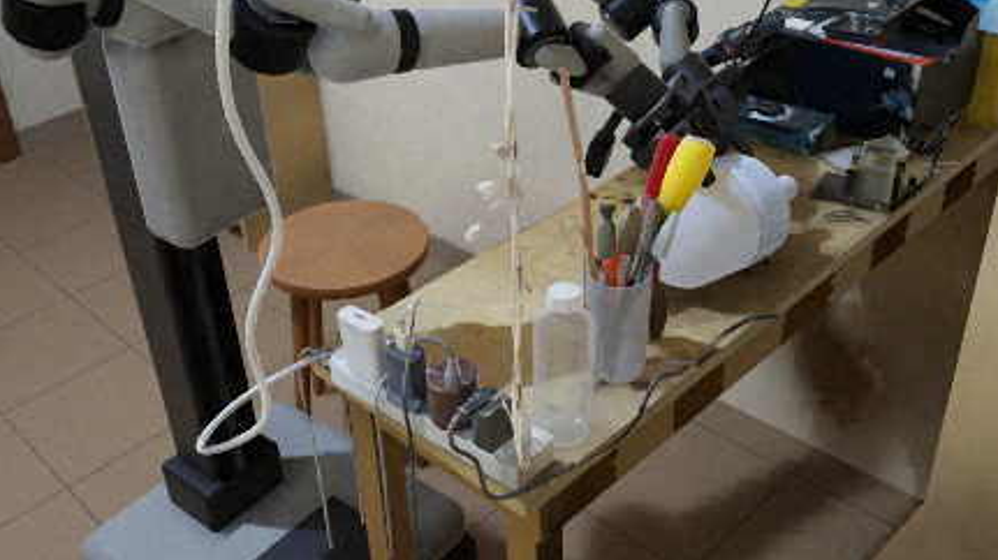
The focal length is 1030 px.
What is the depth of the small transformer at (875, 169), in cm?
132.9
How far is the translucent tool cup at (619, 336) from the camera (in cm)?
103.0
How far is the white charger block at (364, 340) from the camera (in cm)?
104.3
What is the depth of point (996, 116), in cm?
142.5
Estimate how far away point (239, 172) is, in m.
1.317
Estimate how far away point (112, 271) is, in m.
2.780
